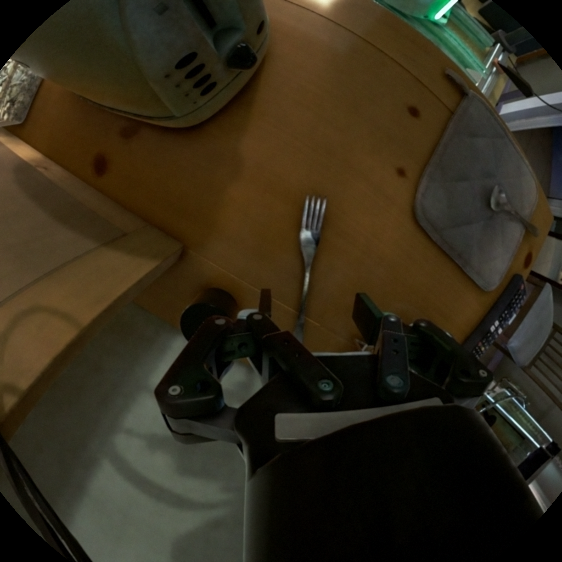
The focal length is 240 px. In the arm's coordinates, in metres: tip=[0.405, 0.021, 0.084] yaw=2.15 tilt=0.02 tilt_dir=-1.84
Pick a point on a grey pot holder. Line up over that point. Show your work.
Grey pot holder: pixel (468, 180)
Going straight down, the gripper lands at: (301, 266)
Gap right in the image ≈ 0.193 m
Gap up in the image ≈ 0.122 m
Image right, in the arm's axes = (cos(yaw), sin(yaw)) = (cos(2.15), sin(2.15)) = (-0.547, 0.837)
Image up, in the arm's axes = (-sin(yaw), cos(yaw)) = (-0.837, -0.547)
Move = gap right × image right + gap up × image up = 0.193 × (-0.547, 0.837) + 0.122 × (-0.837, -0.547) = (-0.208, 0.095) m
New position = tip + move = (0.405, 0.021) + (-0.208, 0.095) = (0.197, 0.116) m
Distance to move = √((-0.208)² + 0.095²) = 0.229 m
Lined up before the move (within 0.02 m)? 0.229 ≥ 0.02, so no
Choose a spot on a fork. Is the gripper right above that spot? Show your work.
Fork: pixel (307, 241)
Going straight down, the gripper lands at: (301, 266)
Gap right in the image ≈ 0.004 m
Gap up in the image ≈ 0.027 m
Image right, in the arm's axes = (cos(yaw), sin(yaw)) = (cos(2.15), sin(2.15)) = (-0.547, 0.837)
Image up, in the arm's axes = (-sin(yaw), cos(yaw)) = (-0.837, -0.547)
Move = gap right × image right + gap up × image up = 0.004 × (-0.547, 0.837) + 0.027 × (-0.837, -0.547) = (-0.025, -0.011) m
New position = tip + move = (0.405, 0.021) + (-0.025, -0.011) = (0.380, 0.010) m
Distance to move = √((-0.025)² + (-0.011)²) = 0.027 m
Lined up (within 0.02 m)? 0.027 ≥ 0.02, so no
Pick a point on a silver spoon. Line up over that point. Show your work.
Silver spoon: pixel (496, 196)
Going straight down, the gripper lands at: (301, 266)
Gap right in the image ≈ 0.248 m
Gap up in the image ≈ 0.115 m
Image right, in the arm's axes = (cos(yaw), sin(yaw)) = (cos(2.15), sin(2.15)) = (-0.547, 0.837)
Image up, in the arm's axes = (-sin(yaw), cos(yaw)) = (-0.837, -0.547)
Move = gap right × image right + gap up × image up = 0.248 × (-0.547, 0.837) + 0.115 × (-0.837, -0.547) = (-0.232, 0.145) m
New position = tip + move = (0.405, 0.021) + (-0.232, 0.145) = (0.173, 0.166) m
Distance to move = √((-0.232)² + 0.145²) = 0.274 m
Lined up before the move (within 0.02 m)? 0.274 ≥ 0.02, so no
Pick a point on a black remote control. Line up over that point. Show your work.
Black remote control: pixel (516, 296)
Going straight down, the gripper lands at: (301, 266)
Gap right in the image ≈ 0.340 m
Gap up in the image ≈ -0.017 m
Image right, in the arm's axes = (cos(yaw), sin(yaw)) = (cos(2.15), sin(2.15)) = (-0.547, 0.837)
Image up, in the arm's axes = (-sin(yaw), cos(yaw)) = (-0.837, -0.547)
Move = gap right × image right + gap up × image up = 0.340 × (-0.547, 0.837) + (-0.017) × (-0.837, -0.547) = (-0.172, 0.294) m
New position = tip + move = (0.405, 0.021) + (-0.172, 0.294) = (0.233, 0.315) m
Distance to move = √((-0.172)² + 0.294²) = 0.341 m
Lined up before the move (within 0.02 m)? 0.341 ≥ 0.02, so no
